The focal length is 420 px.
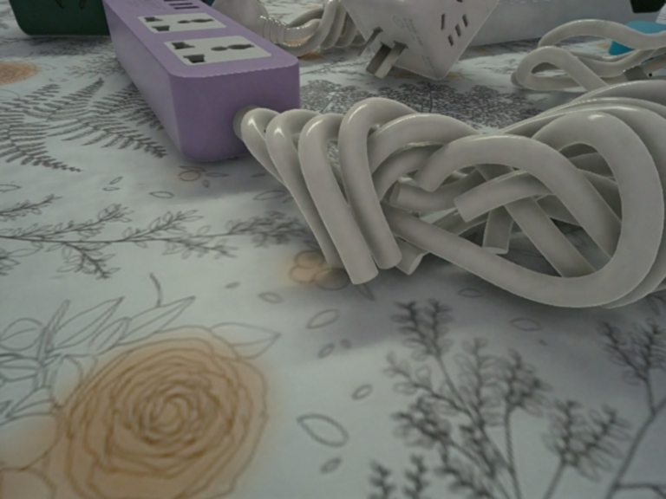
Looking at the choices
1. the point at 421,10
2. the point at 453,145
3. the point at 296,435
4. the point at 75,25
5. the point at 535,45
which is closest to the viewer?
the point at 296,435

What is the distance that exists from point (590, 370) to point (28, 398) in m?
0.118

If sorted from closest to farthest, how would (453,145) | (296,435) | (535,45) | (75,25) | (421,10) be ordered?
1. (296,435)
2. (453,145)
3. (421,10)
4. (75,25)
5. (535,45)

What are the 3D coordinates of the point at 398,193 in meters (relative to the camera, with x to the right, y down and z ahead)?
(0.017, -0.015, 0.112)

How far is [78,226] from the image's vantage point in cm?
12.6

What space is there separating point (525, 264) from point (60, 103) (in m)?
0.209

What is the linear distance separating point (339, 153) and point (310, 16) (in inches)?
8.37

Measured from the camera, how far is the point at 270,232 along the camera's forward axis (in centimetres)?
12.8

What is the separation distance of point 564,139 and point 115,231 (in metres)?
0.121

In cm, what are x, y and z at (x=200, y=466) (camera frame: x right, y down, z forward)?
(-2.3, 3.8, 7.5)

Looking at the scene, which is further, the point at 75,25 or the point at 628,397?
the point at 75,25

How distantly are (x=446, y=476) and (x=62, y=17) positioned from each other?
1.083ft

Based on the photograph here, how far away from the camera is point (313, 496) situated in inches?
2.82

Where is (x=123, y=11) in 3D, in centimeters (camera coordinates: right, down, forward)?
(-10.4, -11.8, 21.0)

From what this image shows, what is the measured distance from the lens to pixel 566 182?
0.092 meters

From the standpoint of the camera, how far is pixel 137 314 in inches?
3.96

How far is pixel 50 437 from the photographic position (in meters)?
0.077

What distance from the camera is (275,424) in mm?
81

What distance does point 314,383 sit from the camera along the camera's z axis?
0.291 ft

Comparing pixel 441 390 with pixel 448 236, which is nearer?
pixel 441 390

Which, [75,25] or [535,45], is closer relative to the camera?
[75,25]

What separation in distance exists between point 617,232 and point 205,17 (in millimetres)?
202

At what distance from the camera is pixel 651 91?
0.354 feet
